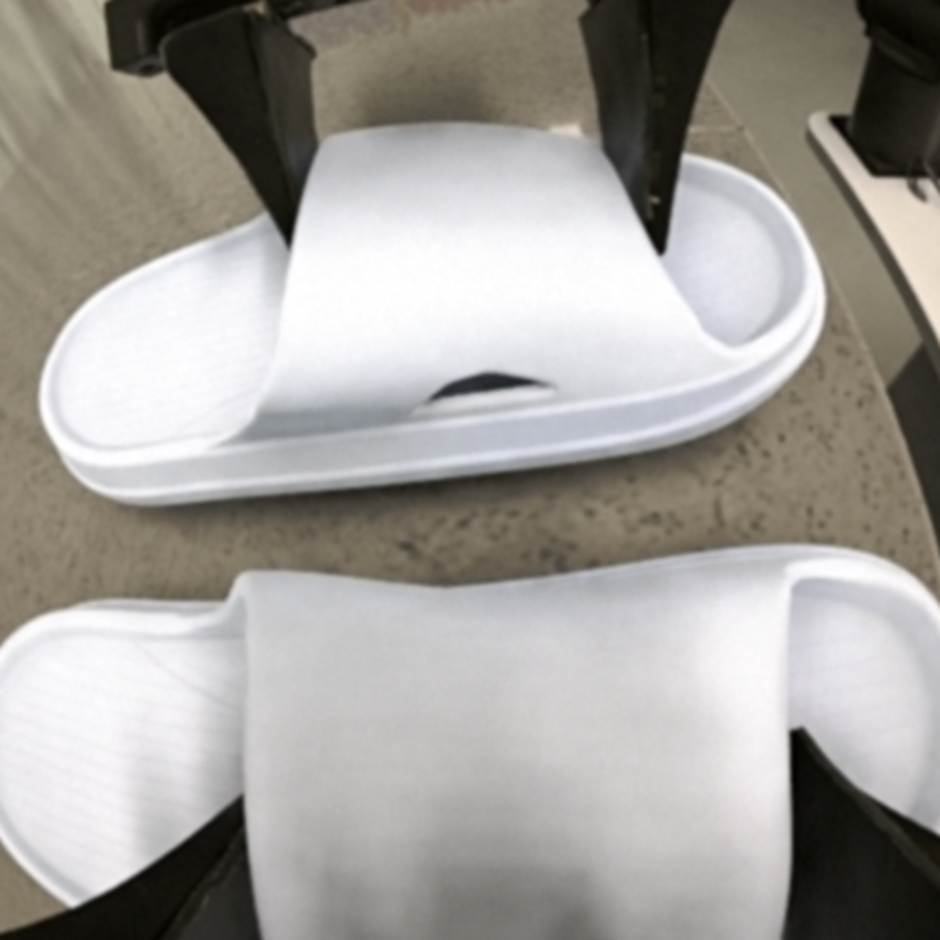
Is the fingertip distance to the pale blue slipper seen at (386, 337) shorter than 4 cm? -> no
